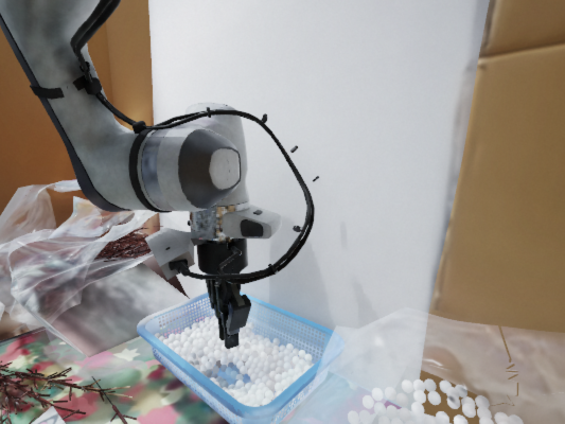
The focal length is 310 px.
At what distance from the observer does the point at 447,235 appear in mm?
360

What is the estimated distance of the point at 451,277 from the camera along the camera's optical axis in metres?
0.362

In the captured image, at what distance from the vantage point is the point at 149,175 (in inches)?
12.11

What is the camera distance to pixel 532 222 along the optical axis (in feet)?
1.022

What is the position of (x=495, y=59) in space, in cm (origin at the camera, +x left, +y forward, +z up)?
(-20.5, 31.9, 14.8)

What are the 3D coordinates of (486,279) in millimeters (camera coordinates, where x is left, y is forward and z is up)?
(-209, 339, -70)

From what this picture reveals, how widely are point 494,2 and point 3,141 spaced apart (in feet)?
3.398

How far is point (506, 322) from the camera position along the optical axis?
33.1 centimetres

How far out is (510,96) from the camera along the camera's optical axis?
31.3cm

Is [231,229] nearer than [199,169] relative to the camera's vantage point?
No

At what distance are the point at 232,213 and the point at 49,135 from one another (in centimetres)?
70.7

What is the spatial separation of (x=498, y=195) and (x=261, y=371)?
0.365 meters

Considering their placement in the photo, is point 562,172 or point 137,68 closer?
point 562,172

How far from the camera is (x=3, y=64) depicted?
737 mm

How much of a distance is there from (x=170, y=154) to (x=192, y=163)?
0.024 m

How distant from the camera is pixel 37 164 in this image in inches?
30.97

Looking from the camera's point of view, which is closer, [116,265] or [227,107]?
[227,107]
